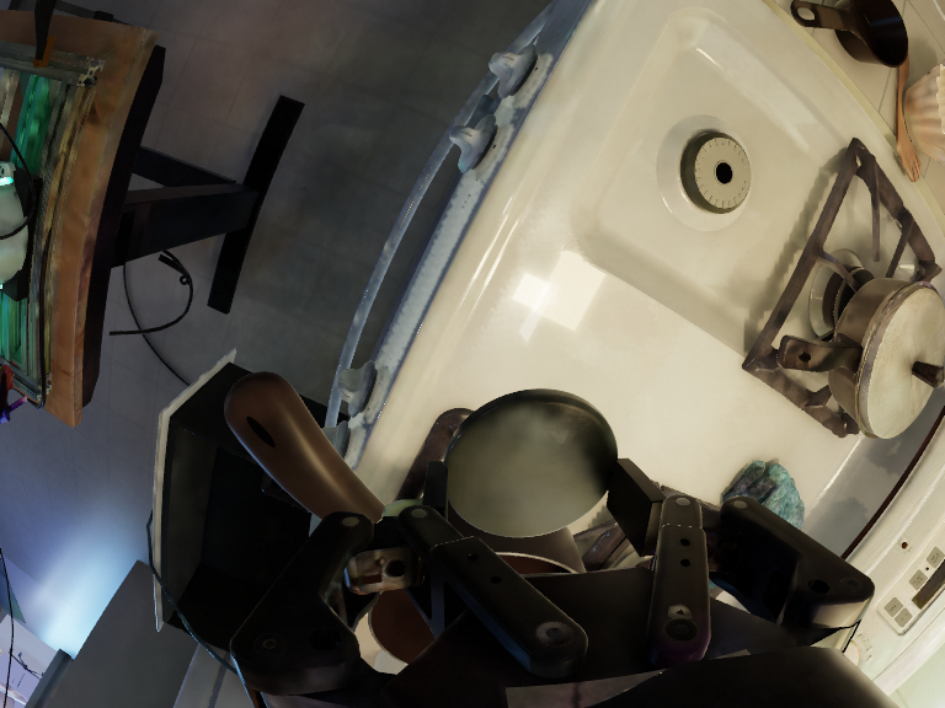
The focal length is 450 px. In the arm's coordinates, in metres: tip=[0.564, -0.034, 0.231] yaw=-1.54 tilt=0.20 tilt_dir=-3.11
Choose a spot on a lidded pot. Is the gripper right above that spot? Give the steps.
Lidded pot: at (850, 336)
Going straight down, the gripper lands at: (491, 331)
Error right in the image ≈ 0.326 m
Error up in the image ≈ 0.019 m
Image right, in the arm's axes = (cos(yaw), sin(yaw)) = (cos(-1.54), sin(-1.54)) = (0.031, -1.000)
Image up, in the arm's axes = (-sin(yaw), cos(yaw)) = (1.000, 0.031)
Move = error right × image right + error up × image up = 0.326 × (0.031, -1.000) + 0.019 × (1.000, 0.031) = (0.029, -0.325) m
Goal = tip + move = (0.564, -0.034) + (0.029, -0.325) = (0.593, -0.359) m
Length of the move = √(0.029² + (-0.325)²) = 0.326 m
Lined up (within 0.02 m)? 0.326 ≥ 0.02, so no
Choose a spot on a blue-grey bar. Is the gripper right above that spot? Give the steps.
Blue-grey bar: at (468, 112)
Going straight down, the gripper lands at: (491, 331)
Error right in the image ≈ -0.017 m
Error up in the image ≈ 0.188 m
Image right, in the arm's axes = (cos(yaw), sin(yaw)) = (cos(-1.54), sin(-1.54)) = (0.031, -1.000)
Image up, in the arm's axes = (-sin(yaw), cos(yaw)) = (1.000, 0.031)
Move = error right × image right + error up × image up = -0.017 × (0.031, -1.000) + 0.188 × (1.000, 0.031) = (0.187, 0.023) m
Goal = tip + move = (0.564, -0.034) + (0.187, 0.023) = (0.751, -0.011) m
Length of the move = √(0.187² + 0.023²) = 0.188 m
Lined up (within 0.02 m)? 0.188 ≥ 0.02, so no
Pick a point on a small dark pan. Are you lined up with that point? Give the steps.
Small dark pan: at (854, 28)
Going straight down, the gripper lands at: (491, 331)
Error right in the image ≈ 0.303 m
Error up in the image ≈ 0.298 m
Image right, in the arm's axes = (cos(yaw), sin(yaw)) = (cos(-1.54), sin(-1.54)) = (0.031, -1.000)
Image up, in the arm's axes = (-sin(yaw), cos(yaw)) = (1.000, 0.031)
Move = error right × image right + error up × image up = 0.303 × (0.031, -1.000) + 0.298 × (1.000, 0.031) = (0.307, -0.294) m
Goal = tip + move = (0.564, -0.034) + (0.307, -0.294) = (0.871, -0.328) m
Length of the move = √(0.307² + (-0.294)²) = 0.425 m
Lined up (within 0.02 m)? 0.425 ≥ 0.02, so no
